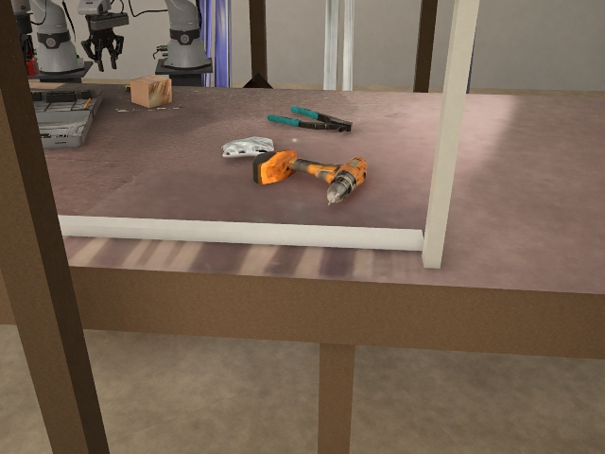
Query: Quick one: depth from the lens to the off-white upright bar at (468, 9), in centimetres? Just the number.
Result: 85.4
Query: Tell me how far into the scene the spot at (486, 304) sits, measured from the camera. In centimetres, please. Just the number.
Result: 103.8
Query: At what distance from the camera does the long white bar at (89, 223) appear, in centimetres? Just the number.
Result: 115.9
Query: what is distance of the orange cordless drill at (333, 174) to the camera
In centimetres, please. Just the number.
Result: 133.3
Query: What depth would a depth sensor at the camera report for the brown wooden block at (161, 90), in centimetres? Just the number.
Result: 192.2
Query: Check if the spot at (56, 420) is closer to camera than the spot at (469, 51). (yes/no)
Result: No.
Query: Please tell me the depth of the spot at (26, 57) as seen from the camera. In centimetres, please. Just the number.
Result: 186.0
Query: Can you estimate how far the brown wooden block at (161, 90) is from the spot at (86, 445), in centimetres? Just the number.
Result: 119.6
